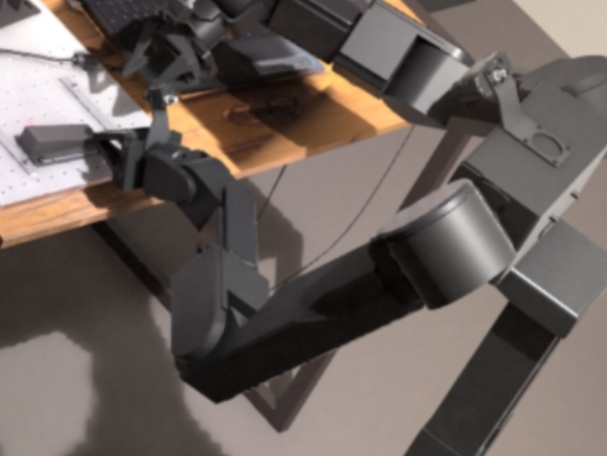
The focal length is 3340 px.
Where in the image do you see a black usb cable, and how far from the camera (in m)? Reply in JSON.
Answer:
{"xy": [84, 59], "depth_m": 4.497}

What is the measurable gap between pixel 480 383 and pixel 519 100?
14.69 inches

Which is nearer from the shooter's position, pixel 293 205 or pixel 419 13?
pixel 419 13

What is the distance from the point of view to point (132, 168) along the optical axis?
4.270 metres

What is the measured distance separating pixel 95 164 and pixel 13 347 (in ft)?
3.122

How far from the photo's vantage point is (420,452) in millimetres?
4122

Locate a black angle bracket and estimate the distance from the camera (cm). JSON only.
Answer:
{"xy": [34, 142], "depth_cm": 429.3}

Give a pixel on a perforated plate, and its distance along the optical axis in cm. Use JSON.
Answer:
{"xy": [43, 100], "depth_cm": 441.4}

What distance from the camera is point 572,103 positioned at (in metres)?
4.041

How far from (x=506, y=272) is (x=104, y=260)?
1.691m

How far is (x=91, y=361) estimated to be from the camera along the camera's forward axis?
209.10 inches

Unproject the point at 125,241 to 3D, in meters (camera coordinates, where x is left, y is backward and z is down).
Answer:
(0.295, -5.521, 0.023)

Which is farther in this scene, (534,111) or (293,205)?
(293,205)

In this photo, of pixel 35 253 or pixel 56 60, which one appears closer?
pixel 56 60

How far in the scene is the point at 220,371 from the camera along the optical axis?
3.989 m

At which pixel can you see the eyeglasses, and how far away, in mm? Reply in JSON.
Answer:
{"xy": [280, 108], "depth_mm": 4654}

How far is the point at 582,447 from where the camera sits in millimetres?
5706

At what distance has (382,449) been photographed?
5.469m

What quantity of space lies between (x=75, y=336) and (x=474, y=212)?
1.671 metres

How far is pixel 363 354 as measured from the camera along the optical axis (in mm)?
5630

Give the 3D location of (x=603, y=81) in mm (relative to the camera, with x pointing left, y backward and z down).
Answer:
(-365, -4083, -179)
